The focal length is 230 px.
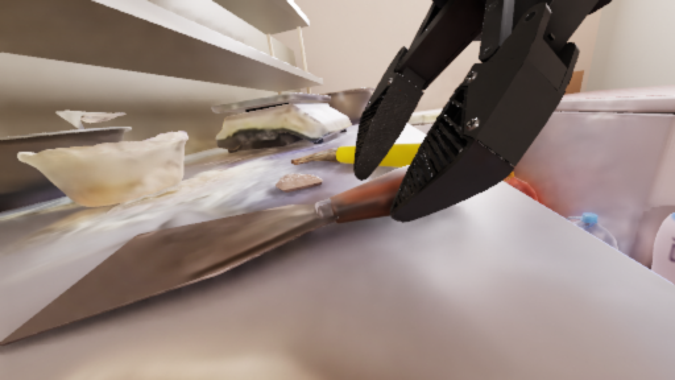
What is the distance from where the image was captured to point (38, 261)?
160mm

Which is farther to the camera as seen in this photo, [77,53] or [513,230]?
[77,53]

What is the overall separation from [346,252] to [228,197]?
17.9 cm

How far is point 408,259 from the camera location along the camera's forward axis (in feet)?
0.36

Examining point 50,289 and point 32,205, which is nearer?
point 50,289

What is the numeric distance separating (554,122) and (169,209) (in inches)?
75.44

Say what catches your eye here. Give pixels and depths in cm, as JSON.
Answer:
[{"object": "yellow handled metal scraper", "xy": [334, 153], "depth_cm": 33.0}]

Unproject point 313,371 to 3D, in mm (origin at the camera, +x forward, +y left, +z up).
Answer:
(67, 7, -53)

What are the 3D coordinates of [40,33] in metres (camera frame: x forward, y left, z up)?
(0.387, 0.507, 0.267)

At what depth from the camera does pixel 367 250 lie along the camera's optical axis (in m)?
0.12

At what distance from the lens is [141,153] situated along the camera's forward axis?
0.27 m

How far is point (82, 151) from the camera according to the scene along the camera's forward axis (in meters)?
0.24

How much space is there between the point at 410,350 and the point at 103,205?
1.229 feet

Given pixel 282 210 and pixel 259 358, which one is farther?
pixel 282 210

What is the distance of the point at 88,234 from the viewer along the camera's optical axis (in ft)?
0.65

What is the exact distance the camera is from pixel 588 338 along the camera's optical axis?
6.5 cm

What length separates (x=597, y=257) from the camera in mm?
94

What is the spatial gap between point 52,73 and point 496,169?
3.226ft
